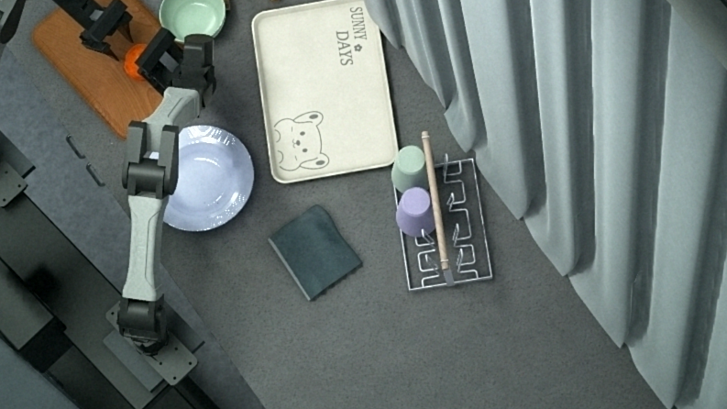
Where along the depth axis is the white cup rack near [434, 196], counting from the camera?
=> about 3.87 m
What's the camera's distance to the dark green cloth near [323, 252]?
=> about 4.03 m
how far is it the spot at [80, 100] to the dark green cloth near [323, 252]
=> about 0.62 m
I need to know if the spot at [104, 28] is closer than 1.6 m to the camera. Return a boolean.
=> false
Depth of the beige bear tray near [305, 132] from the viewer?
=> about 4.12 m
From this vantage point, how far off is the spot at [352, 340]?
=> about 3.97 m
